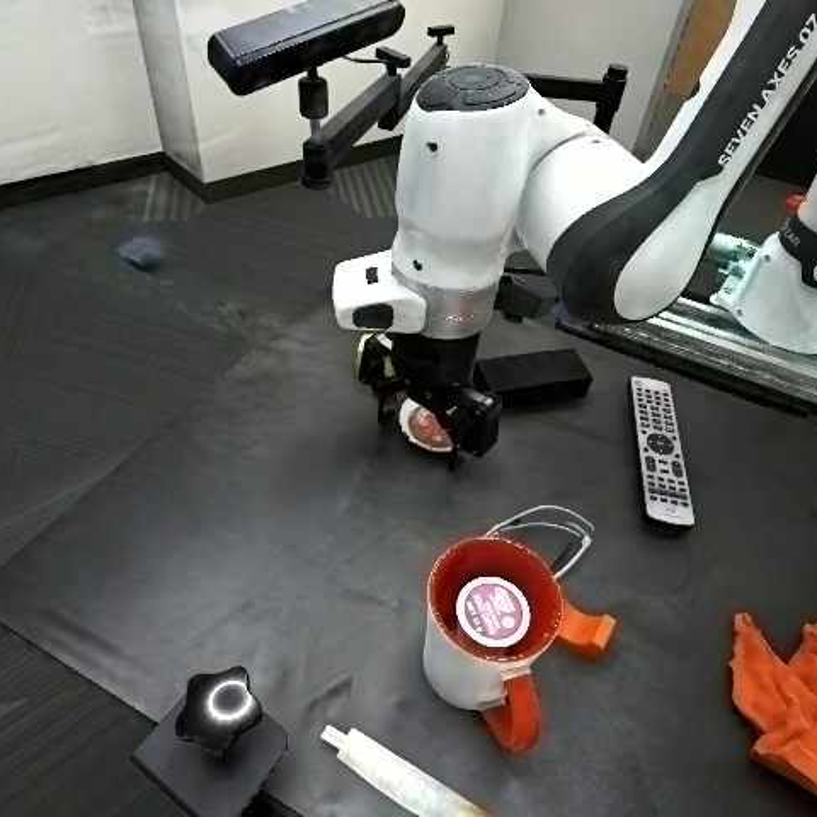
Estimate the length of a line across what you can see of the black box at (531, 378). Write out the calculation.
Physical span ~ 13.2 cm
Opposite edges: (474, 386), (588, 371)
Apparent span = sqrt((588 - 474)**2 + (386 - 371)**2) = 115 px
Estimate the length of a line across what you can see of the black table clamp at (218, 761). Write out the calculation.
Physical span ~ 7.9 cm
Opposite edges: (181, 810), (261, 706)
Apparent span = sqrt((261 - 181)**2 + (810 - 706)**2) = 131 px
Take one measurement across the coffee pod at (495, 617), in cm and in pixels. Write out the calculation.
Physical span ~ 4.9 cm
Opposite edges: (458, 617), (529, 617)
Apparent span = 529 - 458 = 71 px
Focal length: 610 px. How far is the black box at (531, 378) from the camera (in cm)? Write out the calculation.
Distance = focal length * physical span / apparent span = 610 * 13.2 / 115 = 70.0 cm
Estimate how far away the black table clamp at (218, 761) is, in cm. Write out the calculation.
Distance = focal length * physical span / apparent span = 610 * 7.9 / 131 = 36.8 cm
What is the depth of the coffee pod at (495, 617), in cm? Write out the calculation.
Distance = focal length * physical span / apparent span = 610 * 4.9 / 71 = 42.1 cm
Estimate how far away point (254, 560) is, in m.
0.52
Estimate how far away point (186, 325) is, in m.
2.00
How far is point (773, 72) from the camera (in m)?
0.33
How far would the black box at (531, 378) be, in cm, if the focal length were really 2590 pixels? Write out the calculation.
Distance = focal length * physical span / apparent span = 2590 * 13.2 / 115 = 297.3 cm
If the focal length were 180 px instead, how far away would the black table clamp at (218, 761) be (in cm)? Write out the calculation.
Distance = focal length * physical span / apparent span = 180 * 7.9 / 131 = 10.9 cm
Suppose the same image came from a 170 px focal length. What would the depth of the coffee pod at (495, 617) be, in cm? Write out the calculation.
Distance = focal length * physical span / apparent span = 170 * 4.9 / 71 = 11.7 cm
